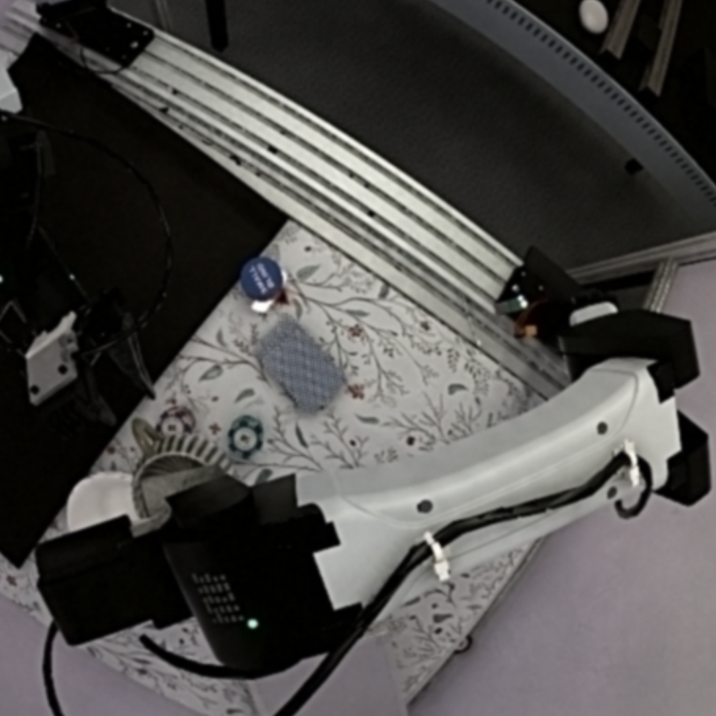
[request] depth from camera for the blue small blind button at (260, 273)
I need it in inches.
[reply] 21.4
[request] I'm checking: the playing cards at (291, 361) further than 40 in from the camera?
[reply] No.
[request] Identify the one closer to the camera: pixel (516, 123) or pixel (183, 372).
[reply] pixel (183, 372)
[request] the depth at pixel (287, 202), in inches?
[reply] 22.9
[request] Find the depth of pixel (616, 114). I need it in inches.
[reply] 27.9
[request] Range to pixel (136, 104), in inches?
[reply] 20.6
